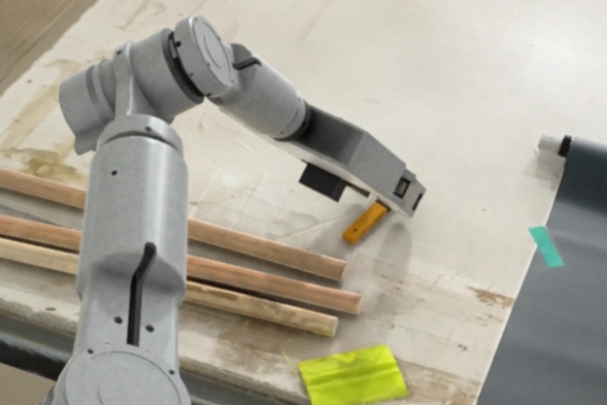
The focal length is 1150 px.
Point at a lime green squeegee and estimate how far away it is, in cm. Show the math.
Location: (334, 389)
Endpoints: (307, 388), (398, 369)
Size in pixels = √((398 - 307)² + (388 - 369)²) = 93 px
Actual size ≈ 9.3 cm
Depth = focal length · actual size / size in pixels = 1150 · 9.3 / 93 = 115.0 cm
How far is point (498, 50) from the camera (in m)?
1.54
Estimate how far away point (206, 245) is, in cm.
127.3
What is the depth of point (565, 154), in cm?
135.5
